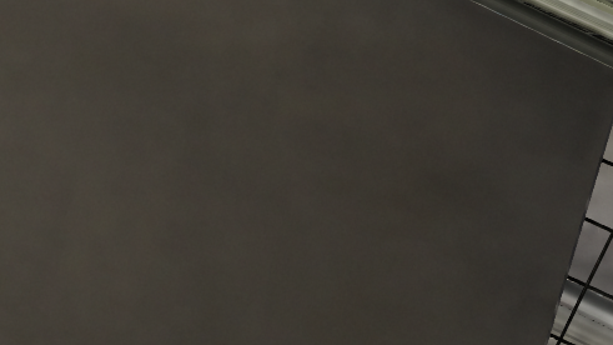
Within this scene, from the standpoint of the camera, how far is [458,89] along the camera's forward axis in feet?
1.37

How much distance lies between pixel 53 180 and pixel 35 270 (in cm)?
1.9

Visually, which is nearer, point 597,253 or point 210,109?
point 210,109

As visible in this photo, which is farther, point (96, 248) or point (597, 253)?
point (597, 253)

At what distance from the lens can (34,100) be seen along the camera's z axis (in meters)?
0.44

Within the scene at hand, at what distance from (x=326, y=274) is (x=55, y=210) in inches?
2.27

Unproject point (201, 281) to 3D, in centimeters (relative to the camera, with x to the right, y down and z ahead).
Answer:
(-2.1, 2.2, 43.0)

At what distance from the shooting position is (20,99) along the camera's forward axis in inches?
17.20

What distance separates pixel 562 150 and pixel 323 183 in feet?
0.16

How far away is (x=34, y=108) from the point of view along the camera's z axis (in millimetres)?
436

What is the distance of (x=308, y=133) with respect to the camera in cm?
42.5

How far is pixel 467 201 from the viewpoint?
1.375 ft

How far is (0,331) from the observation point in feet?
1.44

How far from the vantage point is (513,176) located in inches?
16.42

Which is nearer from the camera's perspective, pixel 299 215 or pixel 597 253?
pixel 299 215

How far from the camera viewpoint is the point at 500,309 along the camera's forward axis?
41.8 cm

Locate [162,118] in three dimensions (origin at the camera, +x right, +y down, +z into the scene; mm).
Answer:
(-29, -11, 431)

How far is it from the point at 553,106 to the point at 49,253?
0.11 metres

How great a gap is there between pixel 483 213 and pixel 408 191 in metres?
0.01

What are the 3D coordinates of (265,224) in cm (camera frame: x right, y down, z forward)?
(-0.8, 1.0, 42.7)

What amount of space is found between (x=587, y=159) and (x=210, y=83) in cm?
7.7
